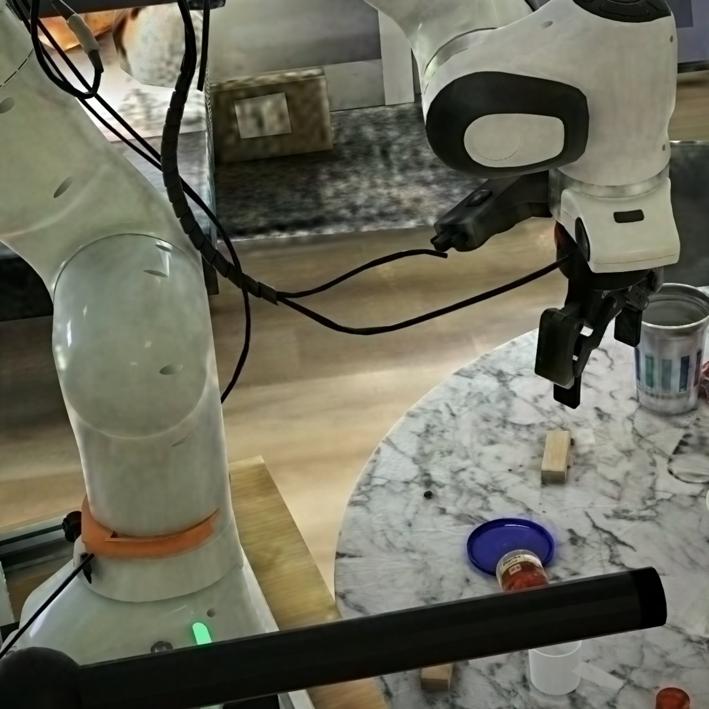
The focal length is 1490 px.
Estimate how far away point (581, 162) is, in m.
1.05
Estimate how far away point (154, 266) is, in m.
1.01
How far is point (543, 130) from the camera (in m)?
1.01
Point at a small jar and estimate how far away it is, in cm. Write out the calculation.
Position in the image: (513, 570)
Endpoints: (496, 573), (541, 564)
Size in the image = sqrt((541 - 496)^2 + (573 - 564)^2) = 46 px
Actual size ≈ 4.4 cm
Depth = focal length * actual size / size in the image = 1490 * 4.4 / 46 = 142.5 cm
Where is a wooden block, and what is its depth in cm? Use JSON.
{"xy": [548, 471], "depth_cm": 157.2}
